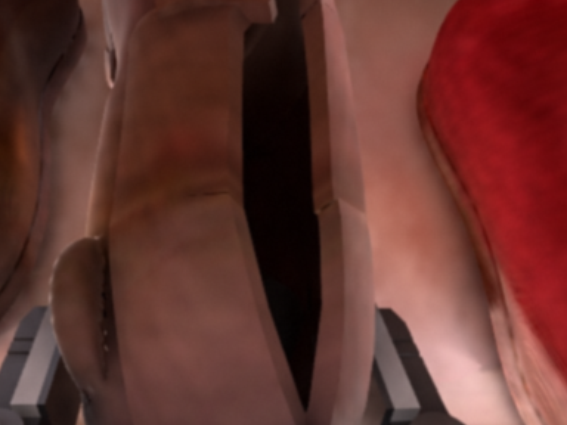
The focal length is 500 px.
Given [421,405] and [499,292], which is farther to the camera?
[499,292]

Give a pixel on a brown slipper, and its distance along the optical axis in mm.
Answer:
[214, 316], 90 mm

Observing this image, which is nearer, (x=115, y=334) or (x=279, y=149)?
(x=115, y=334)

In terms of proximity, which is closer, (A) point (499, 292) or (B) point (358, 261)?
(B) point (358, 261)

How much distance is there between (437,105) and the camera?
250 millimetres

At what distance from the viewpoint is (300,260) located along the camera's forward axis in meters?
0.15

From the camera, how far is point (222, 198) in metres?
0.10

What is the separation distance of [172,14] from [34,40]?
5.11 inches

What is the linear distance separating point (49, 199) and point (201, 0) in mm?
121

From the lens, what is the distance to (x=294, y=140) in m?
0.16

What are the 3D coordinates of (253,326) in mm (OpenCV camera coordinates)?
(-6, 21, 89)

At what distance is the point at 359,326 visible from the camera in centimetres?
9.6

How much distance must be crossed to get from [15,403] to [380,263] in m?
0.15

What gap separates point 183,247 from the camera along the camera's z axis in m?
0.10

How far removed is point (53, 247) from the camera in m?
0.20

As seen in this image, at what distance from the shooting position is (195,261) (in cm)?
9.5

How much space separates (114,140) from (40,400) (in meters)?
0.07

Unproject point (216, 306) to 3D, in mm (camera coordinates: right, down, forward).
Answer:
(-13, 17, 91)
